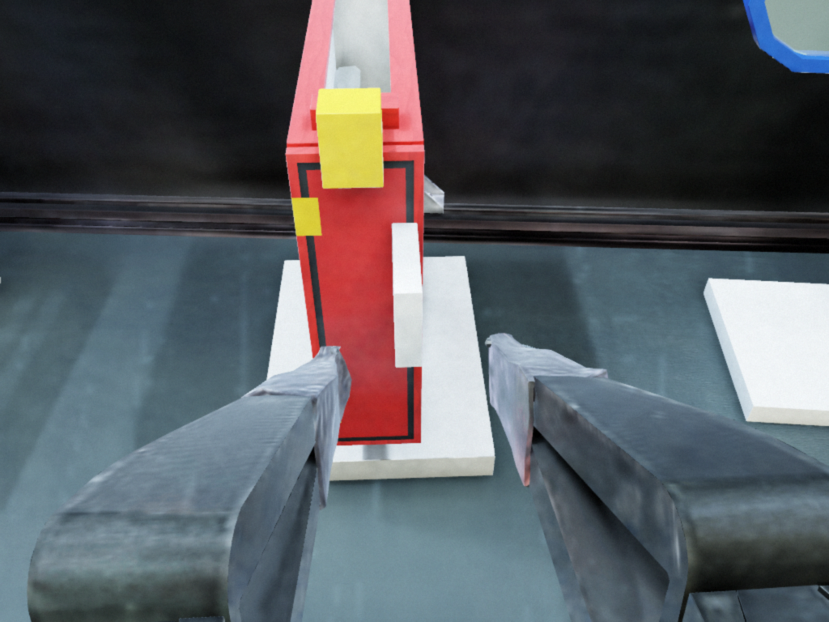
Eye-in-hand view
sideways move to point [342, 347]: left 0.022 m
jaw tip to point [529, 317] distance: 0.281 m
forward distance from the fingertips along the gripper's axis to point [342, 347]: 0.091 m
